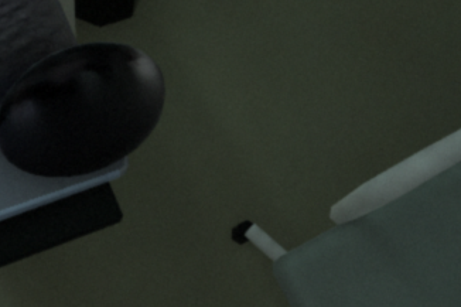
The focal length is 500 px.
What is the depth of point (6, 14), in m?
0.296
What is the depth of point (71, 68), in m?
0.255
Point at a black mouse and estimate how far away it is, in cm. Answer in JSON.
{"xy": [99, 115], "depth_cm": 25.2}
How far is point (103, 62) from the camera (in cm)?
26.0
